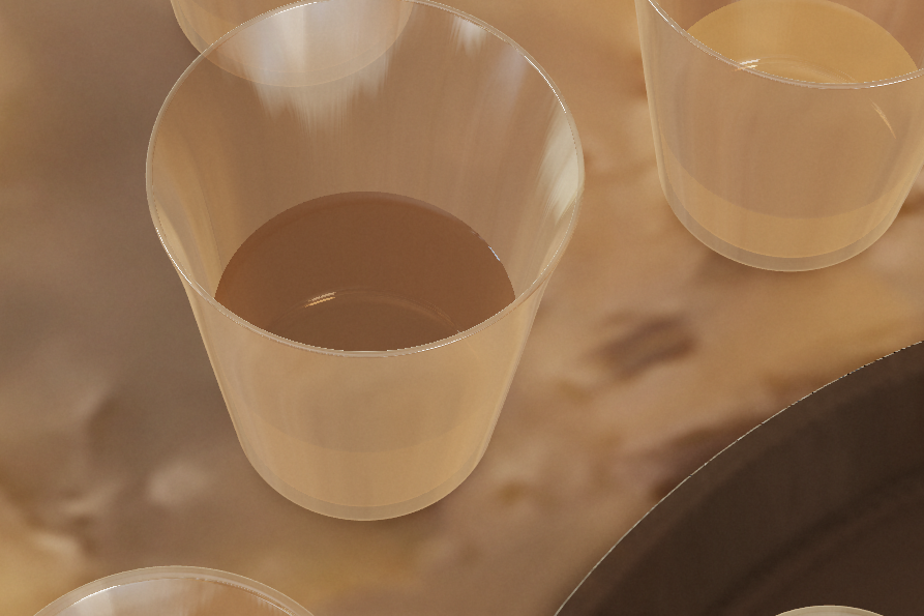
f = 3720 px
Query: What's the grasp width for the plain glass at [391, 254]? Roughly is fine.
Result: 7 cm
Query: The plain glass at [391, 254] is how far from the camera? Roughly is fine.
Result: 71 cm
